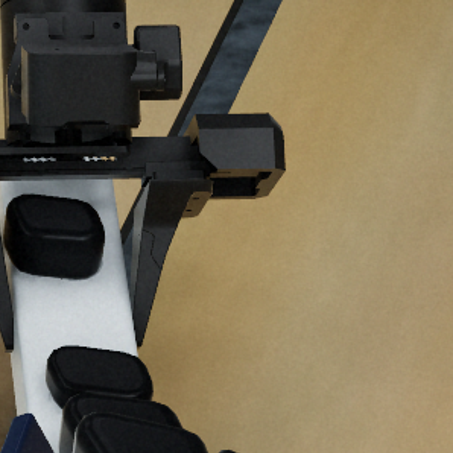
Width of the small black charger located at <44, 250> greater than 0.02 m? yep
